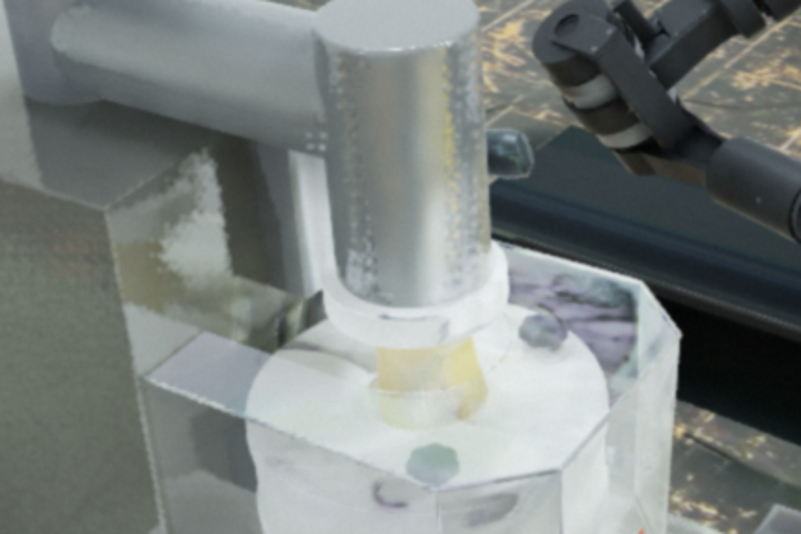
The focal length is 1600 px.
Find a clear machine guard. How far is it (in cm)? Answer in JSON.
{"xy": [432, 491], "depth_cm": 94.4}
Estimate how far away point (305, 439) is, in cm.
98.8
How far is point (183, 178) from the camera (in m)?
1.042
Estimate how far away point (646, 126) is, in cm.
133.6
